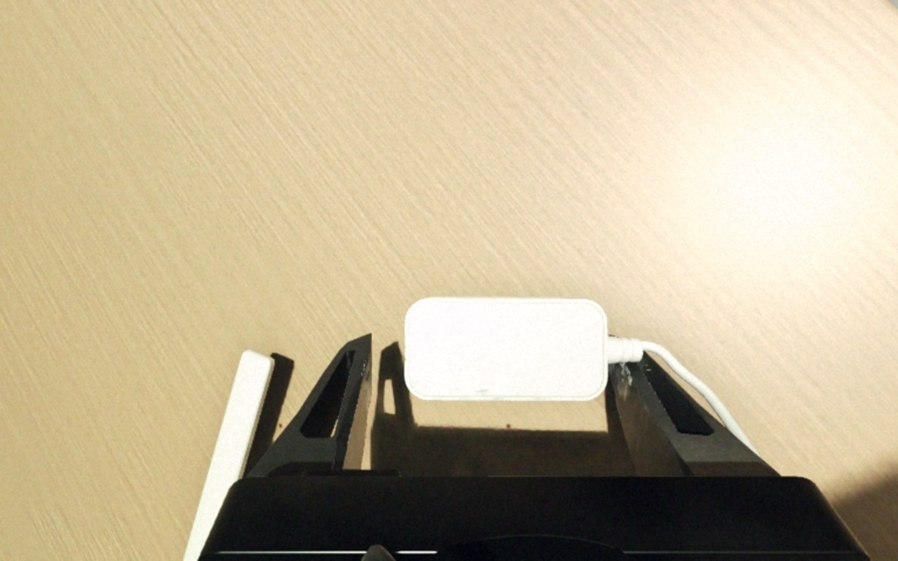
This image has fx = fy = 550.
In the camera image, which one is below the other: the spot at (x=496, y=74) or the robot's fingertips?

the robot's fingertips

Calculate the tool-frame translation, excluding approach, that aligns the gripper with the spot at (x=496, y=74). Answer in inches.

right by 0.2 inches; up by 2.9 inches

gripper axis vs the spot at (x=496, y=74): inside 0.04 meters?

no

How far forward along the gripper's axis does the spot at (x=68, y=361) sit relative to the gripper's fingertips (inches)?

3.4 inches

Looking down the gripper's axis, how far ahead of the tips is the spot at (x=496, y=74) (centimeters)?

6.9 centimeters

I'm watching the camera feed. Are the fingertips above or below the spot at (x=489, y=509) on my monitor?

above

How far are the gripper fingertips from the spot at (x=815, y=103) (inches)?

4.9 inches

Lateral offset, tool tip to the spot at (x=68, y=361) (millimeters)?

left by 210 millimeters

